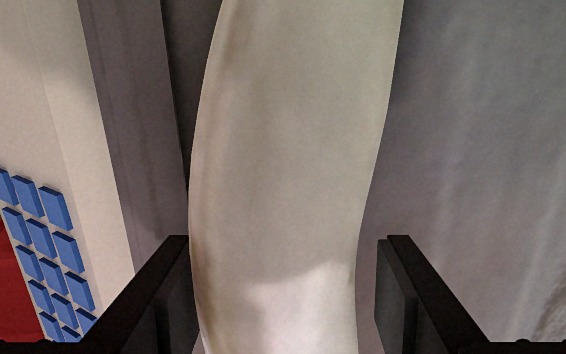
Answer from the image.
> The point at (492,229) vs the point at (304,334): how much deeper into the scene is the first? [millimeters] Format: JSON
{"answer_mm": 60}
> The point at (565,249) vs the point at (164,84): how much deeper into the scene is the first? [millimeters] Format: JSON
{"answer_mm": 51}
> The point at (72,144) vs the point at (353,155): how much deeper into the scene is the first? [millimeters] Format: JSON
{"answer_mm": 84}
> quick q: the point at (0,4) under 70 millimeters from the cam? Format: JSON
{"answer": false}
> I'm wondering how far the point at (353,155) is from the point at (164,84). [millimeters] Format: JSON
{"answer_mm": 68}
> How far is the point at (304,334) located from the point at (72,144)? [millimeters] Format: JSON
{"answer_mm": 123}
